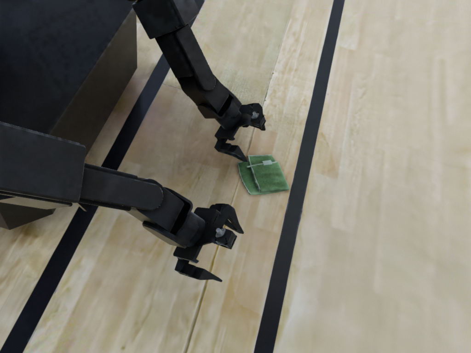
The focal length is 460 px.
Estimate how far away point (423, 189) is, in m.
1.23
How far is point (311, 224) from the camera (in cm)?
110.8
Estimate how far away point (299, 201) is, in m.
1.14
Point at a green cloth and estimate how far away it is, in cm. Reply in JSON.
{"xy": [261, 169], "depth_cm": 116.3}
